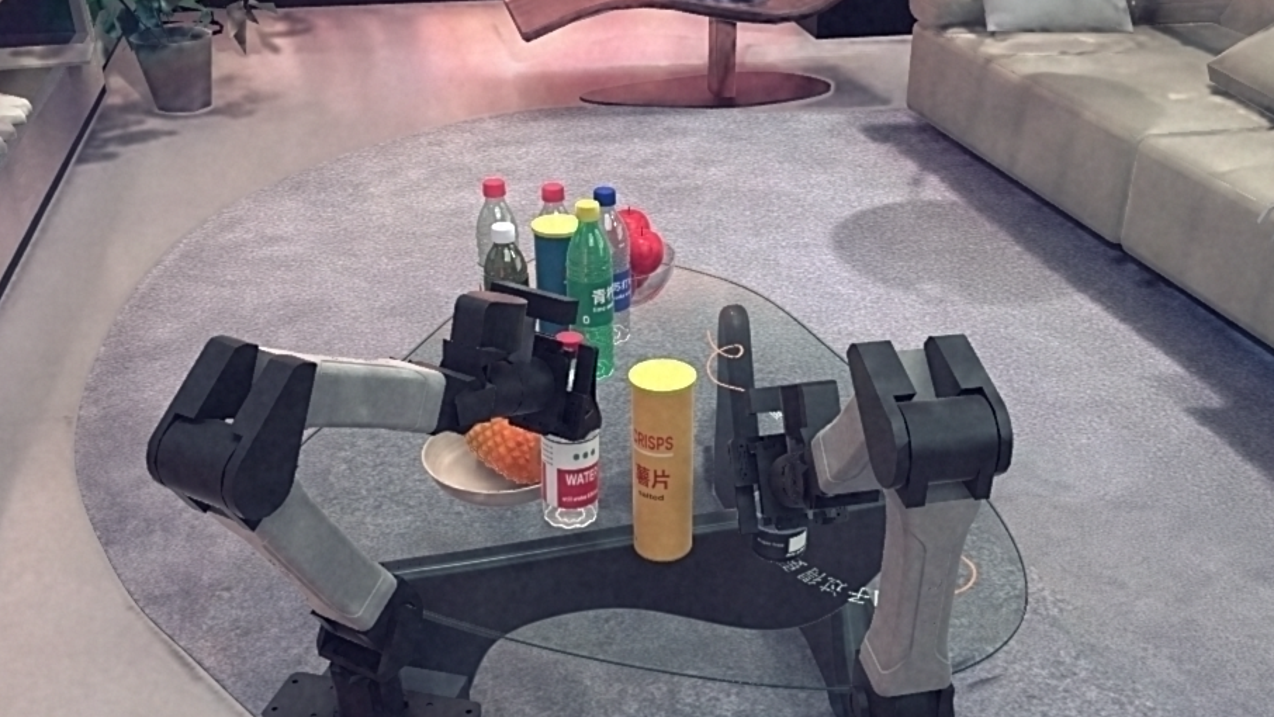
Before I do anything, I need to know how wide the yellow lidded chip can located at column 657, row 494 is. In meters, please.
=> around 0.07 metres
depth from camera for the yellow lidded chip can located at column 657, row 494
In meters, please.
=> around 1.41 metres
